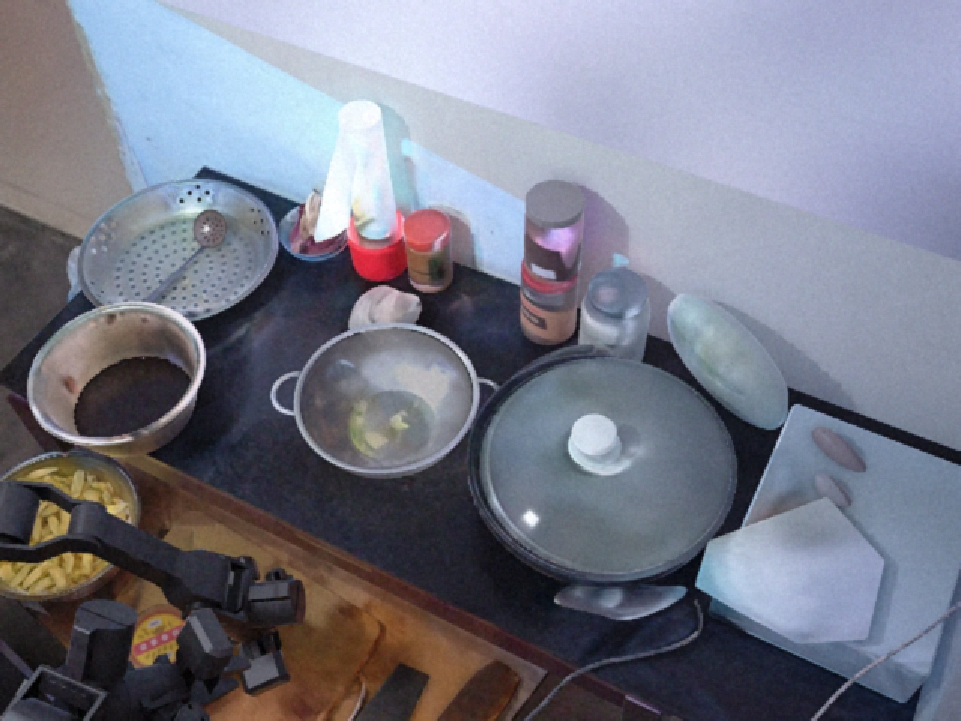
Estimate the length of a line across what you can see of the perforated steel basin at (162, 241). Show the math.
Actual span ≈ 31.3 cm
Opposite edges: (87, 232), (274, 262)
Span in the image = √((274 − 87)² + (262 − 232)²) = 189 px
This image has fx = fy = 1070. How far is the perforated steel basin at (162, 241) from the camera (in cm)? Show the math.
Depth = focal length × actual span / span in the image = 1070 × 31.3 / 189 = 177.2 cm
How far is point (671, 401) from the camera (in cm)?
140.0
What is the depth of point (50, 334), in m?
1.645
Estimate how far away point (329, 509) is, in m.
1.451
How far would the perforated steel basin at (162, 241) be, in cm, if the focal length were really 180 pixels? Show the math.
Depth = focal length × actual span / span in the image = 180 × 31.3 / 189 = 29.8 cm
